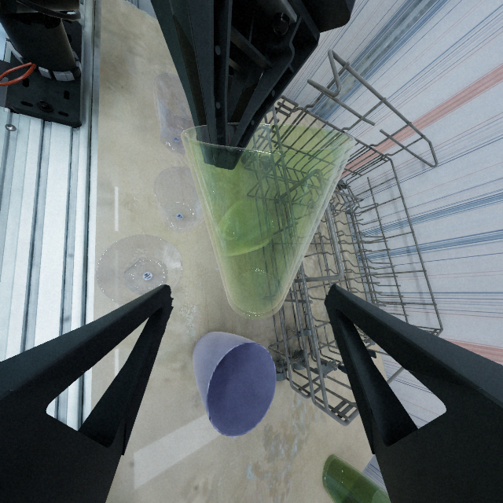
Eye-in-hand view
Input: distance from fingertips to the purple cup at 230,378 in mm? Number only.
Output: 235
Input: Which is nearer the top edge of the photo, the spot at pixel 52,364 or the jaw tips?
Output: the jaw tips
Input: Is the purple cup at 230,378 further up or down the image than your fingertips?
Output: down
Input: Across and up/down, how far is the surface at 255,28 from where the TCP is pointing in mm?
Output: right 3, up 122
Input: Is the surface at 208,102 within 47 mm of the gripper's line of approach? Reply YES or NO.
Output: NO
